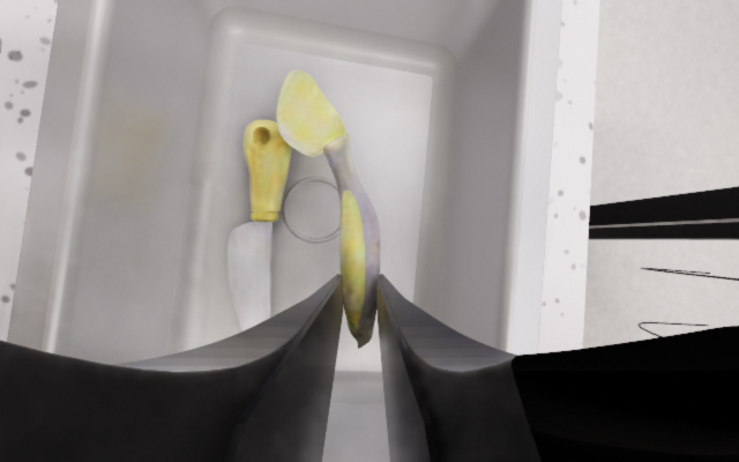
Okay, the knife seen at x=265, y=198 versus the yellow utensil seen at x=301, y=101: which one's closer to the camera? yellow utensil
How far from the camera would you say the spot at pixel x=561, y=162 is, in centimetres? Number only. 11.7
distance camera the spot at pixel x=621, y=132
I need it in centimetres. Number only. 82.5
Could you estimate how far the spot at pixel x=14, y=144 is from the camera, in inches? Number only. 3.6
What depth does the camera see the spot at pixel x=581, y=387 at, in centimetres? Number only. 3.3
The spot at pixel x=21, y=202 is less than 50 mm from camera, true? Nope.
